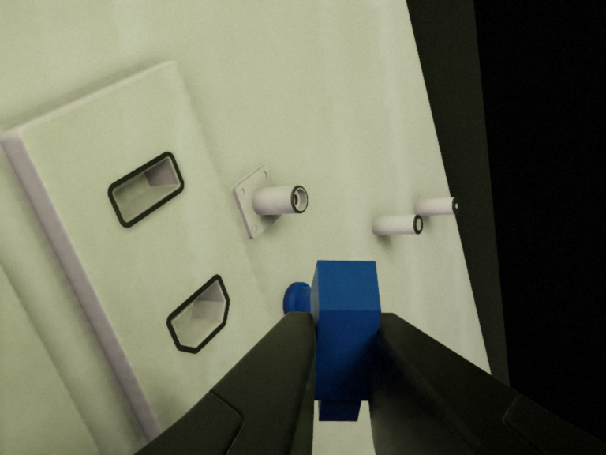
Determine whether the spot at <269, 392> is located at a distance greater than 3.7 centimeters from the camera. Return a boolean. true
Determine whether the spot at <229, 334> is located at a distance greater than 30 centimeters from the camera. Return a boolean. false
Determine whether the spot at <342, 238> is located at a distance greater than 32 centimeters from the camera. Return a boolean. false
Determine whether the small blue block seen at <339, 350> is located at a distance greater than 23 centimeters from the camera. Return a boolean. false
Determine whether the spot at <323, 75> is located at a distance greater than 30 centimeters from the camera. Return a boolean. false
